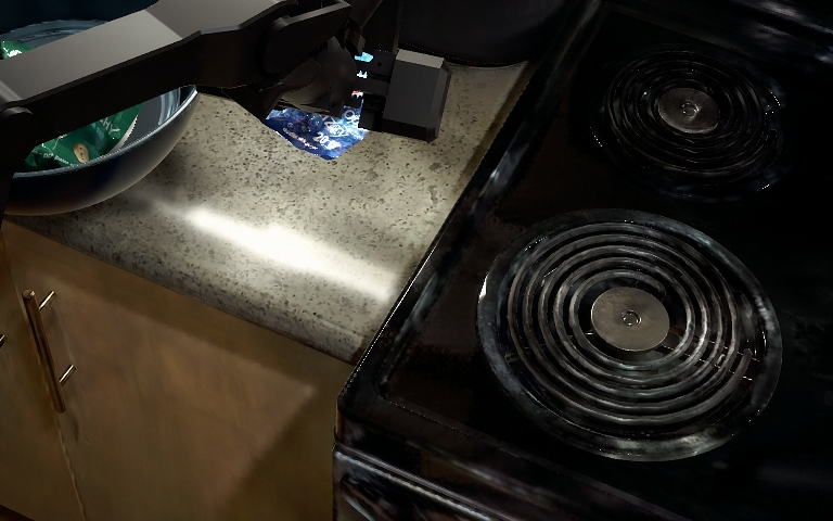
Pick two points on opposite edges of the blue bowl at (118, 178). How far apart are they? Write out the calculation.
True span: about 16.2 cm
Opposite edges: (8, 213), (191, 119)
Apparent span = sqrt((191 - 8)^2 + (213 - 119)^2) = 206 px
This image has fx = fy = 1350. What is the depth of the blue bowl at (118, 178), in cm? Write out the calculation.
Depth = focal length * true span / apparent span = 1350 * 16.2 / 206 = 106.2 cm
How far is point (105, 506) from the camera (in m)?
1.651
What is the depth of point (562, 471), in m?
0.956
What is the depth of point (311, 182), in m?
1.180
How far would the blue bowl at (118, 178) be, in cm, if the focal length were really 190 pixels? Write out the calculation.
Depth = focal length * true span / apparent span = 190 * 16.2 / 206 = 14.9 cm
